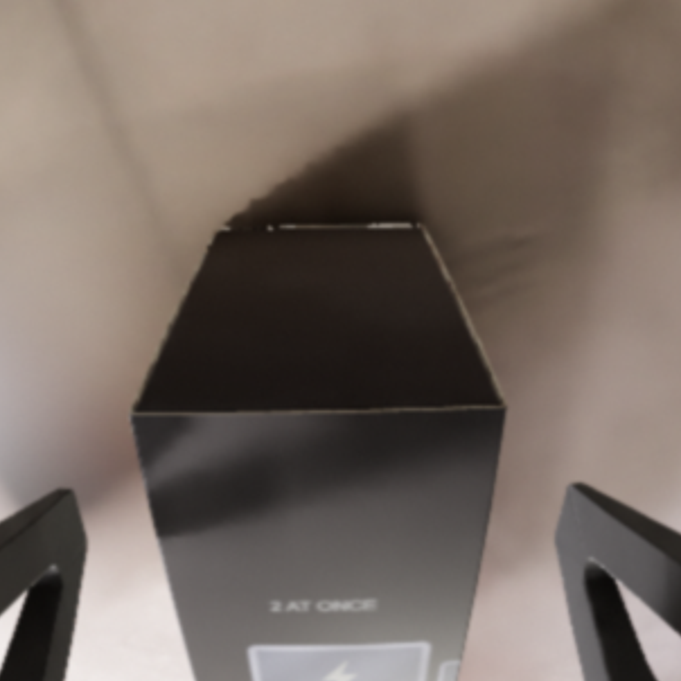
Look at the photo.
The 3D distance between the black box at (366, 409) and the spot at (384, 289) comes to 0.05 metres.
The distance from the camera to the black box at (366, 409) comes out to 0.10 metres.
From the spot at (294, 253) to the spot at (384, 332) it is 0.05 metres.
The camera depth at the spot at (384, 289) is 0.14 metres.
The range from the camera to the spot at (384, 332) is 0.13 metres.
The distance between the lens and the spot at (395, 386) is 0.11 metres.
